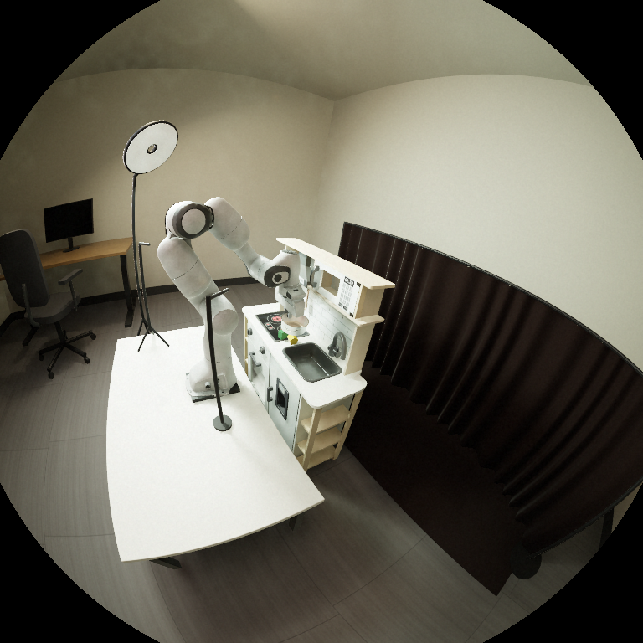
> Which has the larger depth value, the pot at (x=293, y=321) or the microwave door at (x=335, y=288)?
pot
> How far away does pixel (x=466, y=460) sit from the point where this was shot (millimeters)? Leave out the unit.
1193
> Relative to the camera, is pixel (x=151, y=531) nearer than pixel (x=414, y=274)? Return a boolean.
true
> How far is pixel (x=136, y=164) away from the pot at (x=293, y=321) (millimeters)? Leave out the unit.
1146
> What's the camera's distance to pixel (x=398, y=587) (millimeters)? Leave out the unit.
562
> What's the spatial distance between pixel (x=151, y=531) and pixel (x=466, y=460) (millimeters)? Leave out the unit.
1617
